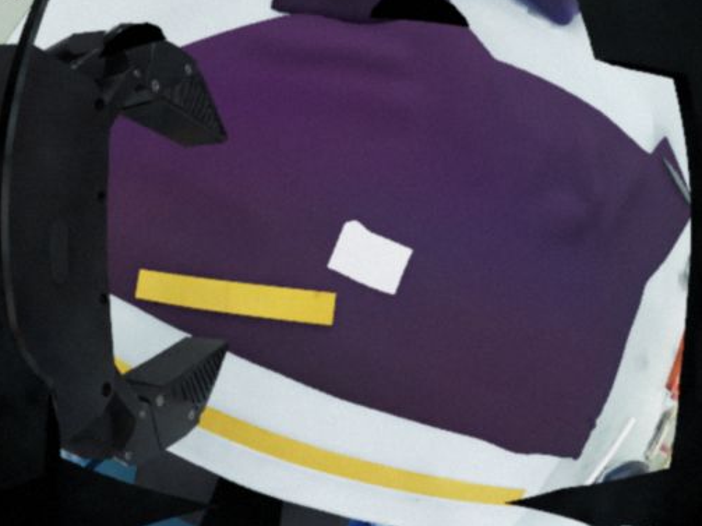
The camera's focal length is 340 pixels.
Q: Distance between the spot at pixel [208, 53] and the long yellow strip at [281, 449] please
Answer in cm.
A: 36.2
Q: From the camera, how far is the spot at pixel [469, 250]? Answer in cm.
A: 27.5
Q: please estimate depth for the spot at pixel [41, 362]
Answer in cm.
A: 4.4
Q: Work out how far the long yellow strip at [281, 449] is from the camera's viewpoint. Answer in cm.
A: 25.8
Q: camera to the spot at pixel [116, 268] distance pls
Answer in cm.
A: 24.3
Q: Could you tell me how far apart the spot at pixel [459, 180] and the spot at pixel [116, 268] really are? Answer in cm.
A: 30.7
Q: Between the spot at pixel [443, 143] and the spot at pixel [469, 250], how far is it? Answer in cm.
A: 9.5
